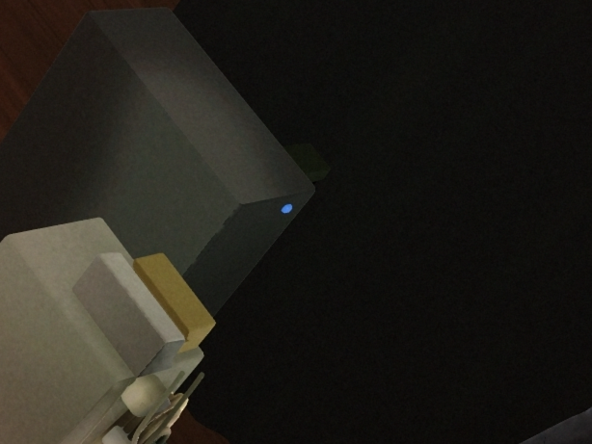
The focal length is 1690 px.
Query: Is the point at <544, 435> at a shallower depth than the point at <58, 277>? Yes or no?
Result: Yes
Query: How far does the camera sit from the point at <166, 263>? No need to be exact.
Result: 6 ft
Query: Tell me the distance from the camera to the point at <51, 303>. No need to be exact.
Result: 6 ft
Query: What's the depth to the point at <5, 381>? No need to be exact.
Result: 6 ft
Query: In this picture, how far from the camera is the point at <89, 320>? No need to be exact.
Result: 6 ft
